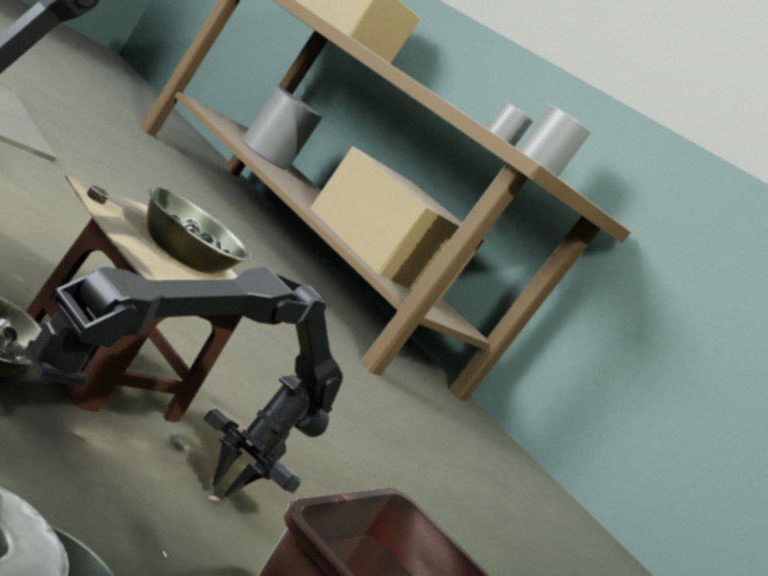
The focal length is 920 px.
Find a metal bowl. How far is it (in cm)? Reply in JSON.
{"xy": [203, 254], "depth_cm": 152.5}
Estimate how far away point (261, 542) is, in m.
1.500
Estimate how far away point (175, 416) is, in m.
1.677
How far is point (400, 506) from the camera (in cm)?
117.2
